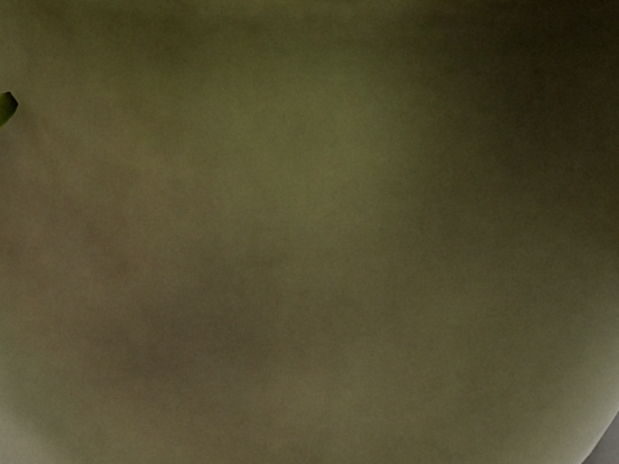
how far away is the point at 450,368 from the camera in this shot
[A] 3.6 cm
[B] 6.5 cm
B
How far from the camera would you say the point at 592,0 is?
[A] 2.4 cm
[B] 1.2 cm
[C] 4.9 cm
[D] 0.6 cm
C
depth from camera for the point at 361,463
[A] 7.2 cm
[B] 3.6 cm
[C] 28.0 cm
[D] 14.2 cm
A
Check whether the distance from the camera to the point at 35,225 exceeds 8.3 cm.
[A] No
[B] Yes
A
